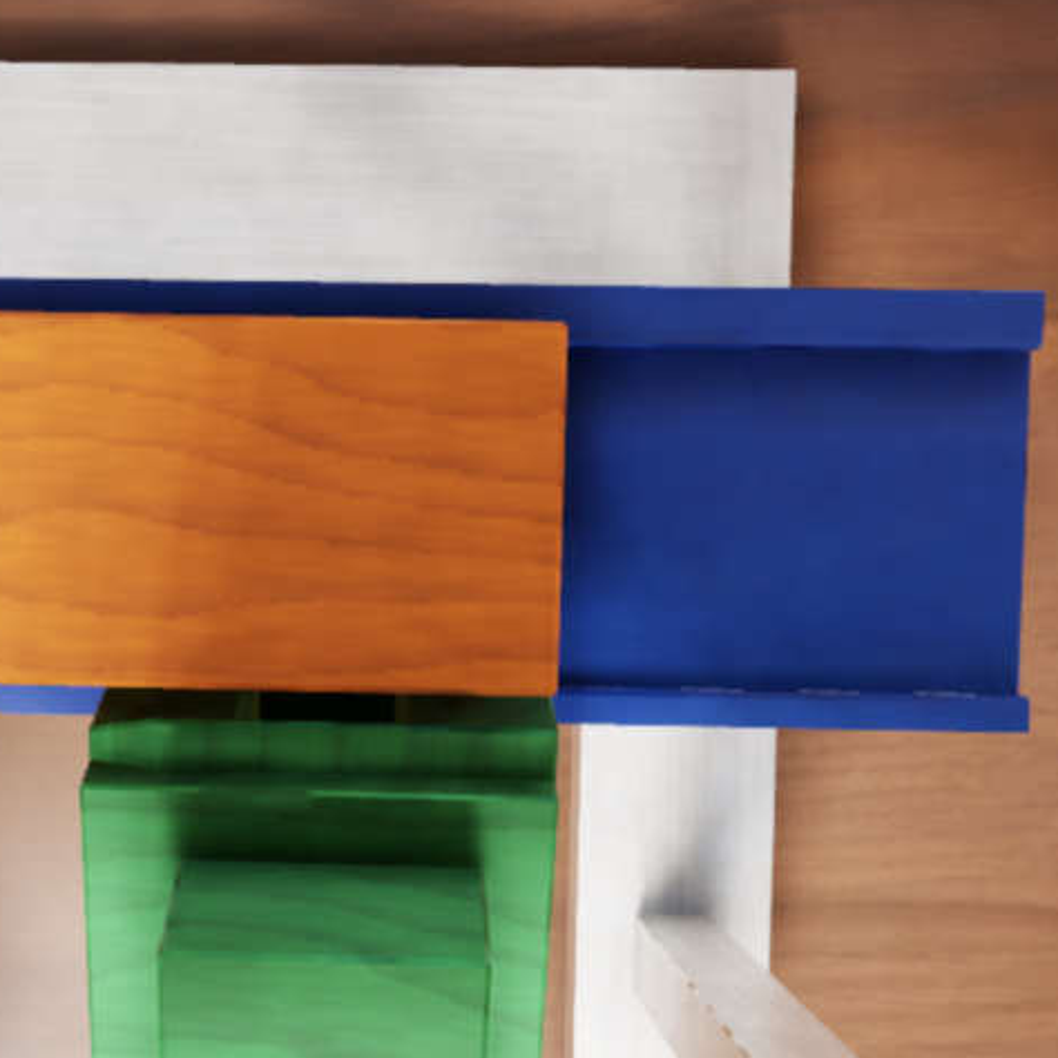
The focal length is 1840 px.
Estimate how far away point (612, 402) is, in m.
0.147
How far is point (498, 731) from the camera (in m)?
0.131
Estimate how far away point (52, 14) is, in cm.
29.5
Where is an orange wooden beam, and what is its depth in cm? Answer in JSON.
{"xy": [195, 429], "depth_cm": 12.8}
